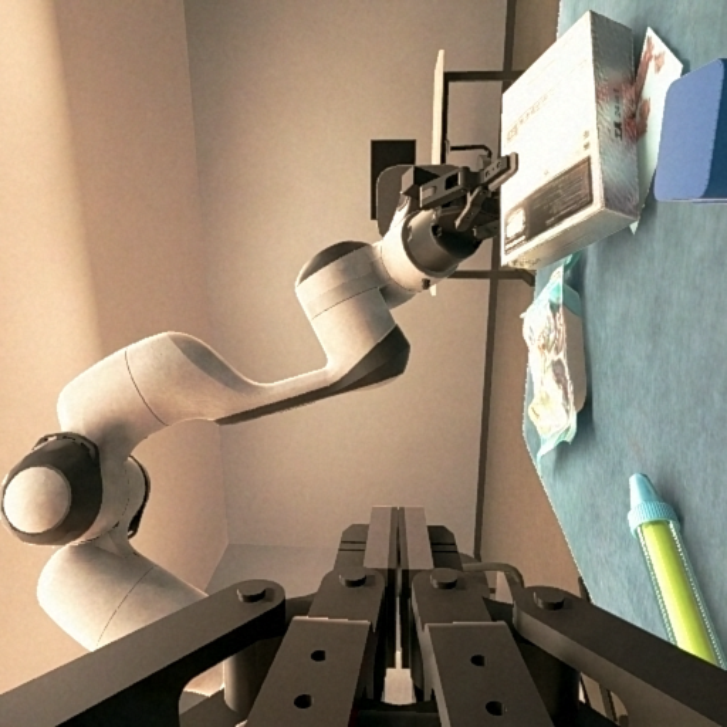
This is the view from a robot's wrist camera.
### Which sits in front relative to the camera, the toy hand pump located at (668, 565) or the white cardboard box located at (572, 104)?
The toy hand pump.

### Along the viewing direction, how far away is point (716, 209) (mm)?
361 mm.

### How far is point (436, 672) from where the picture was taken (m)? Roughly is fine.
0.08 m.

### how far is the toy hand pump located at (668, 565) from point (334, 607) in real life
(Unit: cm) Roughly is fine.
35 cm.

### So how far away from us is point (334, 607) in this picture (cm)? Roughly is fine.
10 cm.

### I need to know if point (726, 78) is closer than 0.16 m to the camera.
No.

